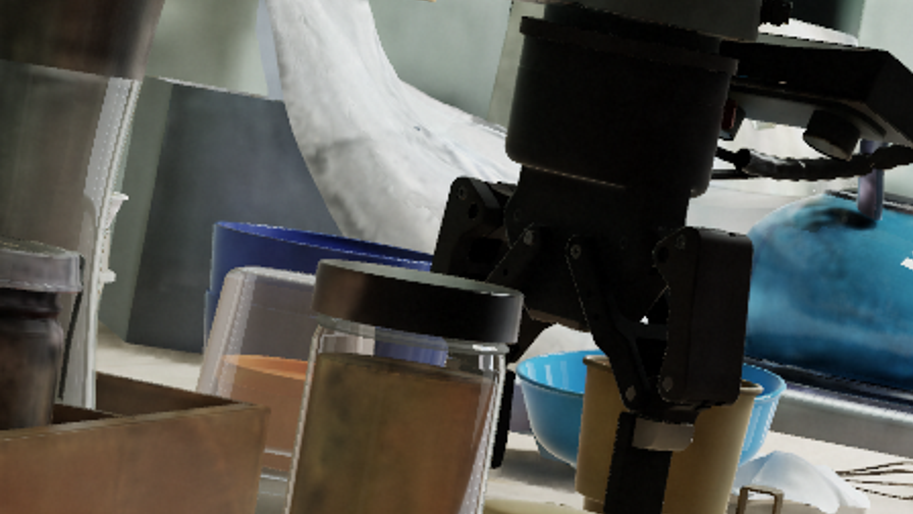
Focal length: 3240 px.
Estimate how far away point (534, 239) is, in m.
1.140
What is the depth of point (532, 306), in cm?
114.8
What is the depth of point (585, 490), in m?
1.230
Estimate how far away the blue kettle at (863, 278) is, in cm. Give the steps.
Physical size ~ 14.1 cm
Edge pixels: (834, 190), (901, 387)
Size in pixels = sqrt((901 - 834)**2 + (387 - 190)**2) = 208 px
Depth = focal length * physical size / size in pixels = 3240 * 14.1 / 208 = 219.6 cm
